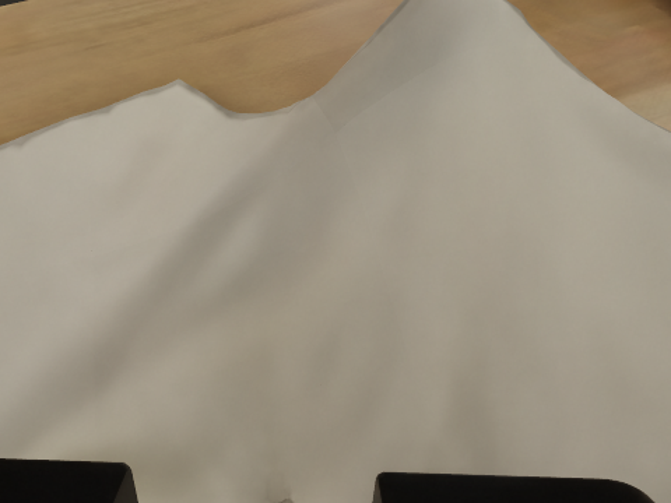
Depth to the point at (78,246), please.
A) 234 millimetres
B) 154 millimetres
A) 234 millimetres
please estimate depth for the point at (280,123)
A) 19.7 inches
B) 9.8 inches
B) 9.8 inches
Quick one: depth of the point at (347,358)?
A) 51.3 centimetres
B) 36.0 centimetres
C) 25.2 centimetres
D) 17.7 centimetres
D) 17.7 centimetres
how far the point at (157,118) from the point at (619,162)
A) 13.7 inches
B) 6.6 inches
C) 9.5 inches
B) 6.6 inches
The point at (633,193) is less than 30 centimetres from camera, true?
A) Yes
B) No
A) Yes
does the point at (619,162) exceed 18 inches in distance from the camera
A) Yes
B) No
B) No
